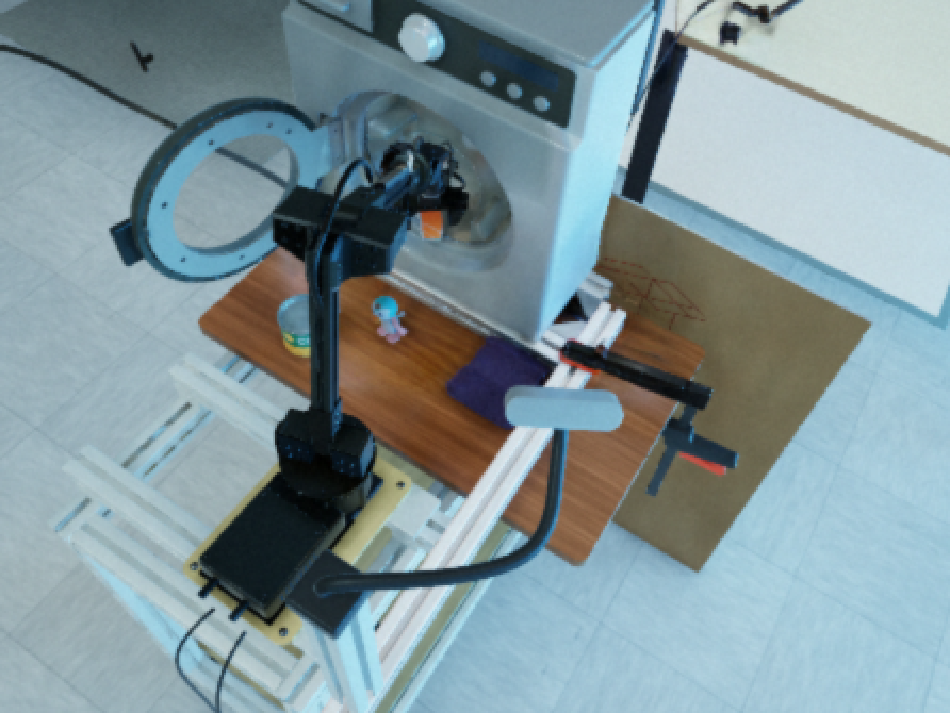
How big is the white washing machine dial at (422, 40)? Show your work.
Real span ≈ 5.0 cm
Edges: (403, 21), (438, 56)
Span in pixels = √((438 - 403)² + (56 - 21)²) = 49 px
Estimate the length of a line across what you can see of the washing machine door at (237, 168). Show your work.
Real span ≈ 24.5 cm
Edges: (163, 274), (284, 102)
Span in pixels = √((284 - 163)² + (274 - 102)²) = 210 px
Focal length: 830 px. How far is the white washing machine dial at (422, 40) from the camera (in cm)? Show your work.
Depth = focal length · real span / span in pixels = 830 · 5.0 / 49 = 84.7 cm
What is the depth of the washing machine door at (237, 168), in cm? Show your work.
Depth = focal length · real span / span in pixels = 830 · 24.5 / 210 = 96.8 cm
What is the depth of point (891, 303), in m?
2.257
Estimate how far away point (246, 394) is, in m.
1.022
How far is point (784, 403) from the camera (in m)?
1.234
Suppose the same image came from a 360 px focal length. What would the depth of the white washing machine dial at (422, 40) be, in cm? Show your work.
Depth = focal length · real span / span in pixels = 360 · 5.0 / 49 = 36.7 cm
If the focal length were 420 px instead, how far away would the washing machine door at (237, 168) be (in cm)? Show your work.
Depth = focal length · real span / span in pixels = 420 · 24.5 / 210 = 49.0 cm
